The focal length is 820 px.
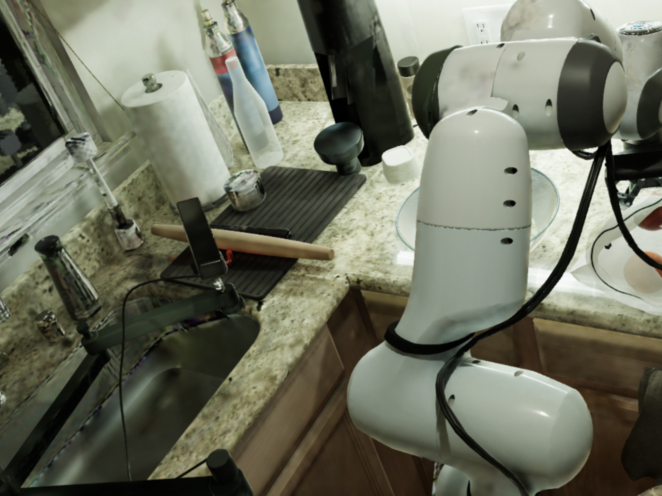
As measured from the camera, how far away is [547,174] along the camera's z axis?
1.647 meters

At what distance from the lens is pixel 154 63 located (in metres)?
1.959

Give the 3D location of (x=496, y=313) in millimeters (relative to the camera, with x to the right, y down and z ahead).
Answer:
(153, 61, 760)

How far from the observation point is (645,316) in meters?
1.280

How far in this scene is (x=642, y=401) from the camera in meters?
1.366

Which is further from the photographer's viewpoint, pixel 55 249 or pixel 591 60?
pixel 55 249

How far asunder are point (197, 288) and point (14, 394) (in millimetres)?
406

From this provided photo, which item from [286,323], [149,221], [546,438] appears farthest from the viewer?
[149,221]

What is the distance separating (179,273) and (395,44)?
2.518 ft

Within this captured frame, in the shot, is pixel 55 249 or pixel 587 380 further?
pixel 55 249

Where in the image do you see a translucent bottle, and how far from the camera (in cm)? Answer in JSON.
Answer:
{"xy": [256, 122], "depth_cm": 192.6}

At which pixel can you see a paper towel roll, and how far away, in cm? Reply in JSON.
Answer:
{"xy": [198, 158], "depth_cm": 185.3}

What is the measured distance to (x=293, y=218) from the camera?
5.802 feet

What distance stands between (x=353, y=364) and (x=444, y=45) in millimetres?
778

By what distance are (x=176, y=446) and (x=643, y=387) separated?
77.5 centimetres

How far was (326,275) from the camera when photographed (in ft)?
5.236

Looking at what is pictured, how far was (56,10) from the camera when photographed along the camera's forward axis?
171.9 cm

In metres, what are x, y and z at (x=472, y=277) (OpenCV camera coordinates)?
(0.129, 0.027, 0.748)

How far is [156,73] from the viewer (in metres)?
1.968

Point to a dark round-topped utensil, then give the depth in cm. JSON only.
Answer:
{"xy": [345, 140], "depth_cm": 179.3}
